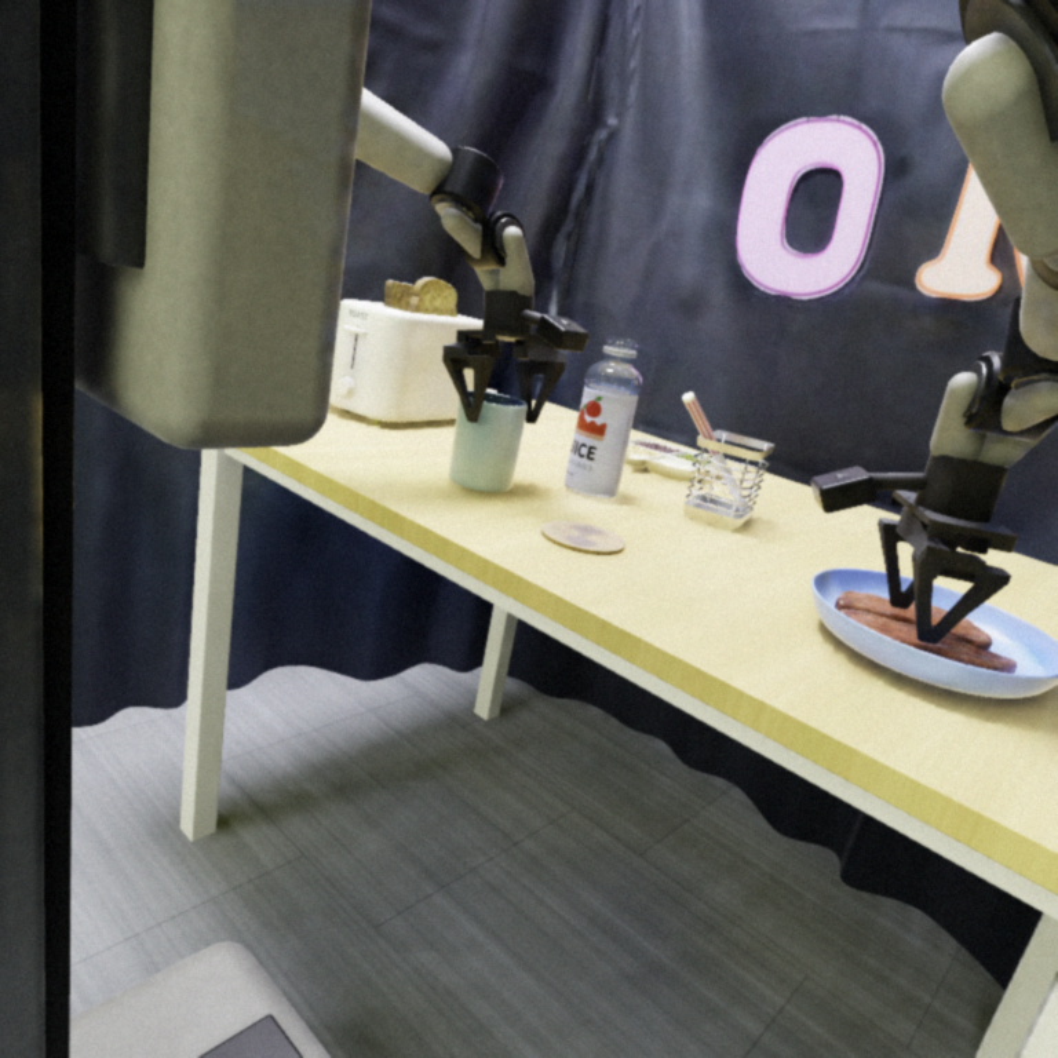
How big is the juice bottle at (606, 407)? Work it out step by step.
Real span ≈ 19.6 cm
Edge pixels: (587, 495), (623, 337)
Span in the image = sqrt((623 - 587)^2 + (495 - 337)^2) = 162 px
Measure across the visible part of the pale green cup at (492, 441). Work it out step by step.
Real span ≈ 7.8 cm
Edge pixels: (453, 434), (519, 446)
Span in the image = sqrt((519 - 453)^2 + (446 - 434)^2) = 67 px
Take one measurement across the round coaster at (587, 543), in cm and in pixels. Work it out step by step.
Real span ≈ 8.7 cm
Edge pixels: (541, 527), (623, 548)
Span in the image = sqrt((623 - 541)^2 + (548 - 527)^2) = 85 px
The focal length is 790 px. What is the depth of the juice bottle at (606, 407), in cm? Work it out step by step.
Depth = focal length * real span / span in the image = 790 * 19.6 / 162 = 95.6 cm
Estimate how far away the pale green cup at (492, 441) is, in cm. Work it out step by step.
Depth = focal length * real span / span in the image = 790 * 7.8 / 67 = 92.0 cm
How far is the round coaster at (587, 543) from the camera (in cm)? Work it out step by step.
Depth = focal length * real span / span in the image = 790 * 8.7 / 85 = 80.9 cm
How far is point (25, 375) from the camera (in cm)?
33.3
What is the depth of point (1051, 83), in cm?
28.4
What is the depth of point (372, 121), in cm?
76.6
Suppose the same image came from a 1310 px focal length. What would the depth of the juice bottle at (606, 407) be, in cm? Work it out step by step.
Depth = focal length * real span / span in the image = 1310 * 19.6 / 162 = 158.5 cm
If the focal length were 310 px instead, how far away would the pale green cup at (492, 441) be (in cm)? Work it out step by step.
Depth = focal length * real span / span in the image = 310 * 7.8 / 67 = 36.1 cm
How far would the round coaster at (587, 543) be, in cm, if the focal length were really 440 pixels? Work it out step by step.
Depth = focal length * real span / span in the image = 440 * 8.7 / 85 = 45.0 cm
